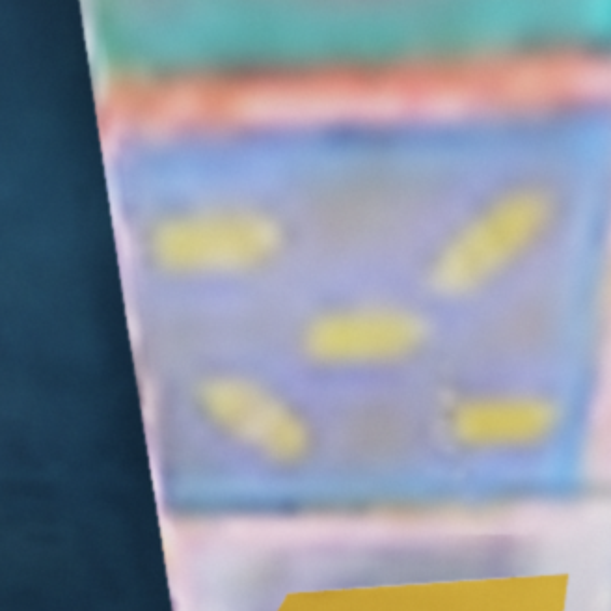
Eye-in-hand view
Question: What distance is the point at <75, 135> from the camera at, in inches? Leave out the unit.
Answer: 4.5

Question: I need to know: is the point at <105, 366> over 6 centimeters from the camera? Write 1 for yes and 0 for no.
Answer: 1

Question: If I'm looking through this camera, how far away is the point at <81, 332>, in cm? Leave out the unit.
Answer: 12.4

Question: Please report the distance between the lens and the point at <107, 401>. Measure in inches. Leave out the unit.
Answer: 5.0

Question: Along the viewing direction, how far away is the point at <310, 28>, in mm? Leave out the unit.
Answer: 76

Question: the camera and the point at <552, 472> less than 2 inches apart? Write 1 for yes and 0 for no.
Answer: 0

